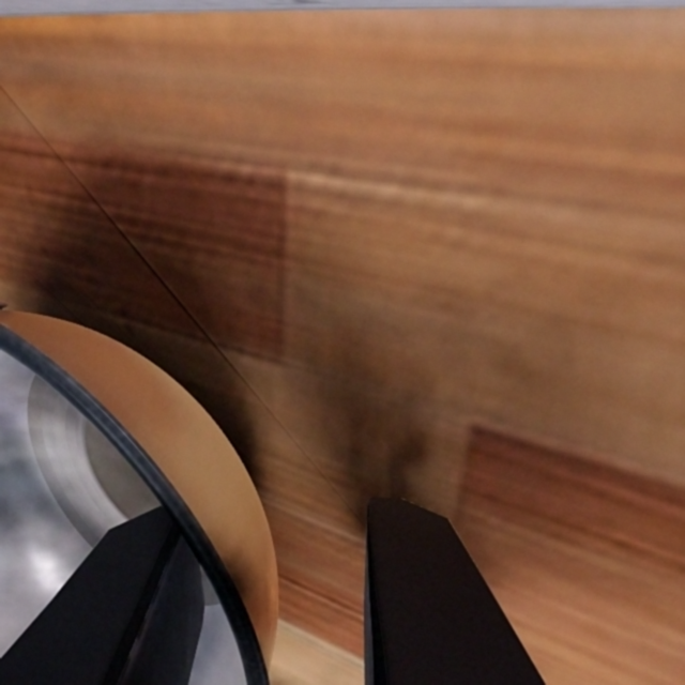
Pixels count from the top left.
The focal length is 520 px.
Would the gripper still be short of the spot at (x=349, y=668) after advancing 0.02 m in the direction it points? No
which way to nudge the arm for the spot at (x=349, y=668), left or right Right
how should u move the fingers to reach the spot at (x=294, y=221) (side, height, depth)
Roughly is fine. Right by 0.00 m, up by 0.05 m, forward by 0.01 m
